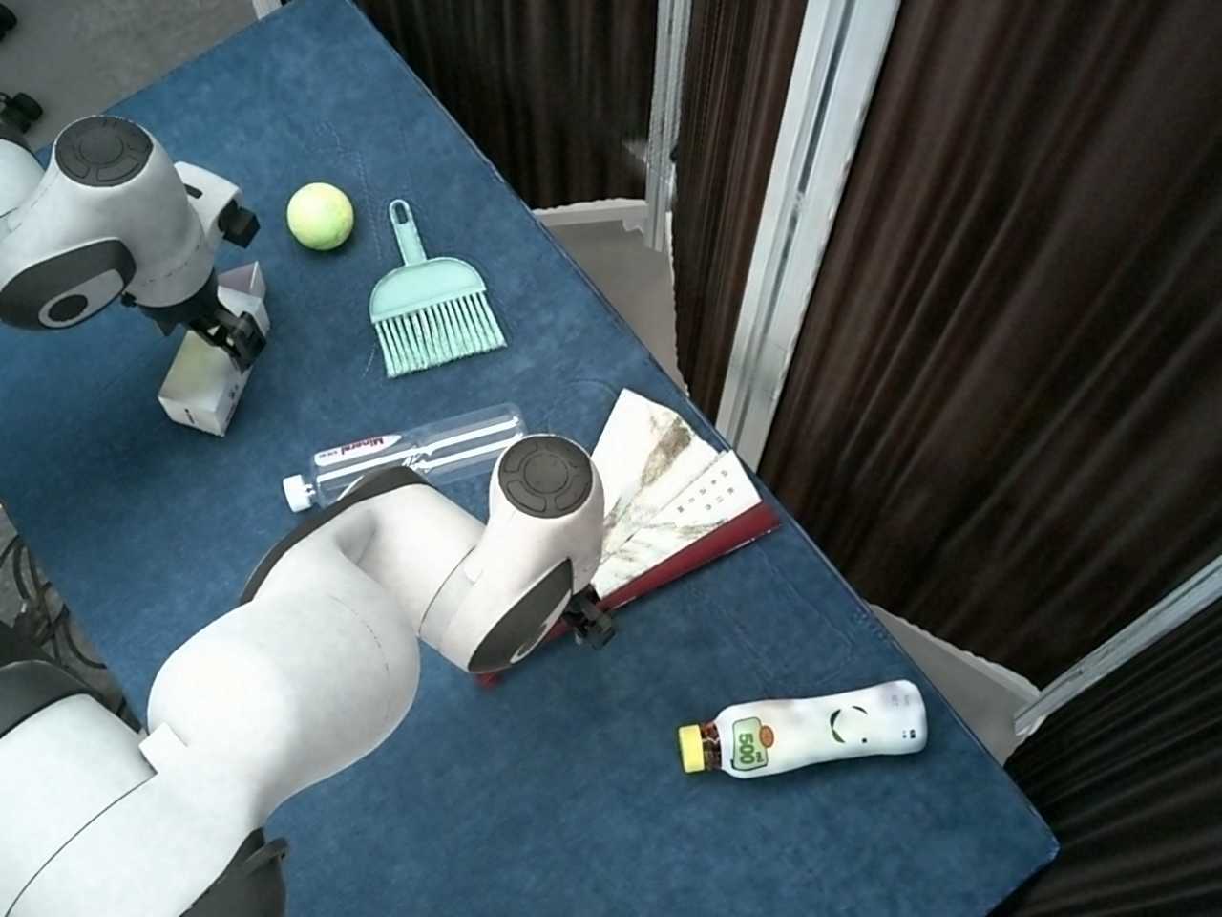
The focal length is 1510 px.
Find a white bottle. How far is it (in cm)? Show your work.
Pixel: (887, 714)
Edge pixels: (702, 747), (926, 712)
Size in pixels = √((926 − 702)² + (747 − 712)²) = 227 px
Actual size ≈ 20.0 cm
Depth = focal length × actual size / size in pixels = 1510 × 20.0 / 227 = 133.0 cm
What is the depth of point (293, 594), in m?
0.859
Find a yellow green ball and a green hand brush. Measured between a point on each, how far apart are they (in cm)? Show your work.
Yellow green ball: at (314, 227), depth ≈ 151.2 cm
Green hand brush: at (434, 287), depth ≈ 154.2 cm
Offset in the image plane ≈ 13.0 cm
Depth offset = 154.2 − 151.2 = 3.0 cm
Straight-line distance = √(offset in the image plane² + depth offset²) = √(13.0² + 3.0²) = 13.3 cm
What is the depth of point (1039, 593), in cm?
174.1
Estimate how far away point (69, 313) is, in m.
1.179
